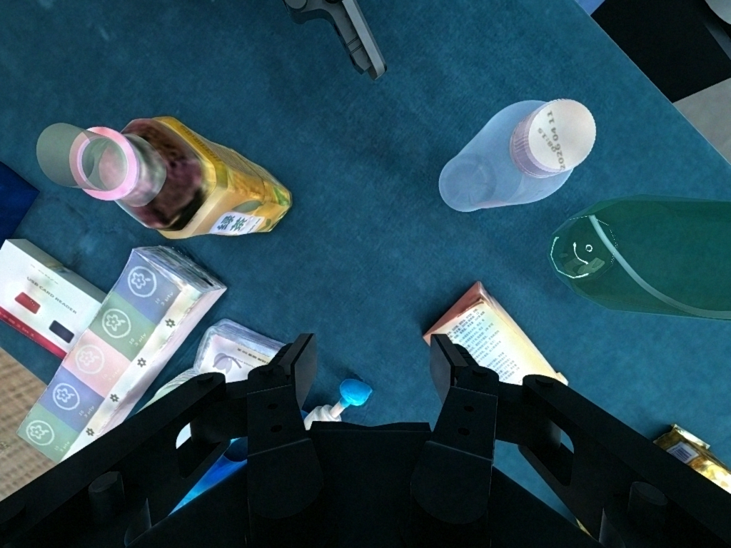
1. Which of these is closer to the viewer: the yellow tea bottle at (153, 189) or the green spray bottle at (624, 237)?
The yellow tea bottle is closer to the camera.
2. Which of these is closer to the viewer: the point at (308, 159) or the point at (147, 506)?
The point at (147, 506) is closer to the camera.
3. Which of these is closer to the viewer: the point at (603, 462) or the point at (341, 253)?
The point at (603, 462) is closer to the camera.
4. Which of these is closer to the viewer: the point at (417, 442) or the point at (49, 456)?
The point at (417, 442) is closer to the camera.
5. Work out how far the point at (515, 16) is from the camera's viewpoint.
That's 27.7 cm.
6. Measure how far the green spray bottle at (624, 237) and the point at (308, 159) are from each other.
Roughly 27.9 cm in a straight line.
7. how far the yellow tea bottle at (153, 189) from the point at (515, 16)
I'd say 34.6 cm.
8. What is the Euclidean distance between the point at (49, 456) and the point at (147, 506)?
That's roughly 42.7 cm.
